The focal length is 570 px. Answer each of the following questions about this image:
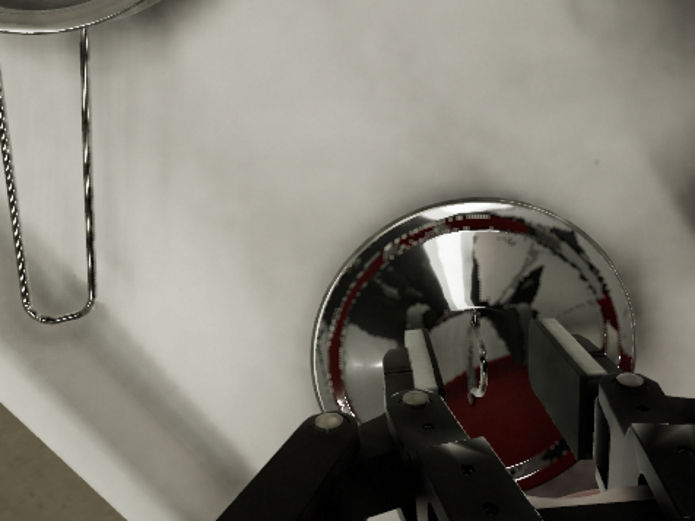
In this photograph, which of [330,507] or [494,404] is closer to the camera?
[330,507]

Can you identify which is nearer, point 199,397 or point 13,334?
point 13,334

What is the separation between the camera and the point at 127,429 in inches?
6.53

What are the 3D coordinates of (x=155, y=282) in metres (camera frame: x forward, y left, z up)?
(0.172, 0.056, -0.006)

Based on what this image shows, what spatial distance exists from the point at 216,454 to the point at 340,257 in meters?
0.076

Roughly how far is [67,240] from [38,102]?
3.8cm

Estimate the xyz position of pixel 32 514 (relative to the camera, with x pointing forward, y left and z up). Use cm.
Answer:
(106.2, 56.1, -45.4)

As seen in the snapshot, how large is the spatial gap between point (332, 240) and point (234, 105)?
0.046 metres

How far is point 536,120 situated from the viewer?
0.158 m

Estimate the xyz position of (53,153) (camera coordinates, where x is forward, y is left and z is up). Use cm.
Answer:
(16.2, 8.1, 3.0)

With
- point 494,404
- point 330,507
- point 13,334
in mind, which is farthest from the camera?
point 494,404

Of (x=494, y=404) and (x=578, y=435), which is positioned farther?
(x=494, y=404)

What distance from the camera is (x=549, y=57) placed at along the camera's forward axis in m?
0.153

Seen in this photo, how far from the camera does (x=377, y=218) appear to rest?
0.166 metres

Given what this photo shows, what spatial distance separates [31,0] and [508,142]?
5.17 inches

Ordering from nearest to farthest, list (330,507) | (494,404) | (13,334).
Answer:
(330,507), (13,334), (494,404)

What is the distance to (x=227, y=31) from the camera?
0.153 meters

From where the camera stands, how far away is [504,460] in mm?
183

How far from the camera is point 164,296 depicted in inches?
6.81

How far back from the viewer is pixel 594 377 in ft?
0.414

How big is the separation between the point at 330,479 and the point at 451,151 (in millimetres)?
96

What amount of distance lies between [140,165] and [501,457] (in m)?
0.141

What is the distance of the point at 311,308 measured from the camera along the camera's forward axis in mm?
173
